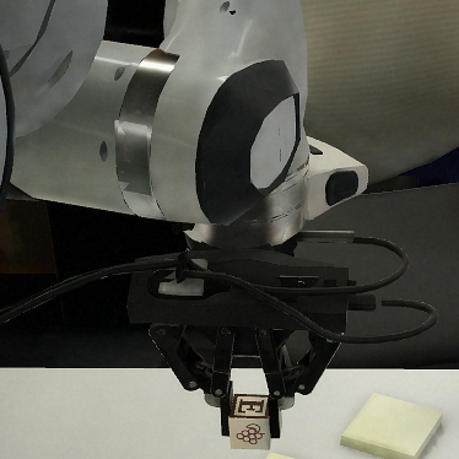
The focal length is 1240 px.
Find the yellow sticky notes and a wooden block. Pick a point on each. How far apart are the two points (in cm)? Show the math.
Yellow sticky notes: pixel (400, 419), depth ~ 122.1 cm
Wooden block: pixel (255, 435), depth ~ 90.6 cm
Difference across the image ~ 12.2 cm
Depth difference = 122.1 - 90.6 = 31.5 cm
Distance = sqrt(difference across the image**2 + depth difference**2) = sqrt(12.2**2 + 31.5**2) = 33.8 cm
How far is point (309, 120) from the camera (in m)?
2.090
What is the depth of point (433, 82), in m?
2.085
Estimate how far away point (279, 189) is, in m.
0.770
